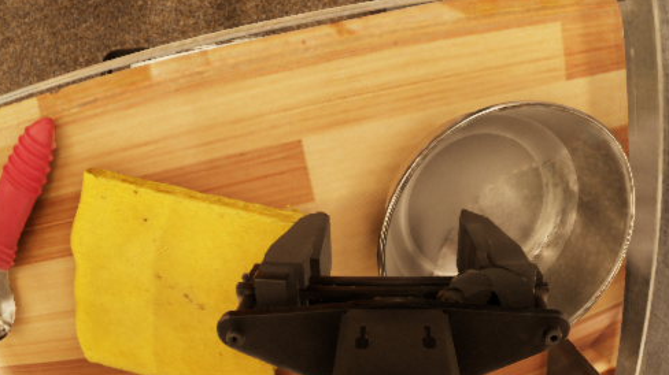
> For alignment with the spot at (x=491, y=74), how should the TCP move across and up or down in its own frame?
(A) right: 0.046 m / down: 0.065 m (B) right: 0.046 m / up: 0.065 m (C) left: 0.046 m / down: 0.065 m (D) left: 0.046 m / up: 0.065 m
B
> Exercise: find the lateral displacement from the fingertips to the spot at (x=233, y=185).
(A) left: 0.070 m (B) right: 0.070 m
A
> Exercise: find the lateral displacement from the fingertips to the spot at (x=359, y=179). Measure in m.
left: 0.015 m
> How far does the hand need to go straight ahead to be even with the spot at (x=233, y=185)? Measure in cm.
1.7 cm
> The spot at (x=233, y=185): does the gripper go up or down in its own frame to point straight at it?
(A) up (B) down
A
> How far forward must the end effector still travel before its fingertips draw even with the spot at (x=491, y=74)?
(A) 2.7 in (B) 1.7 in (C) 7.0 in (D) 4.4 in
B
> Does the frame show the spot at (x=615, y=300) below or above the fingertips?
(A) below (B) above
A
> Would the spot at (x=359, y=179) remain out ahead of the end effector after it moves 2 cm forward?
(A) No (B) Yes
B
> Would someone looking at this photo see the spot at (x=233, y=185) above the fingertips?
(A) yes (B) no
A
